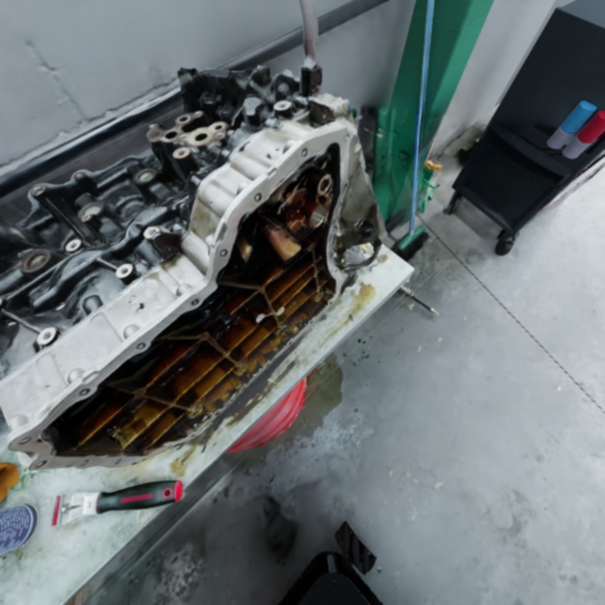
range to the grey engine block seen at x=228, y=275: 11.9 inches
the spot at x=346, y=19 z distance from camera: 28.0 inches
camera range to the wall pipe seen at x=56, y=153: 19.7 inches
closest to lens, the spot at x=579, y=136 or the spot at x=533, y=202: The spot at x=579, y=136
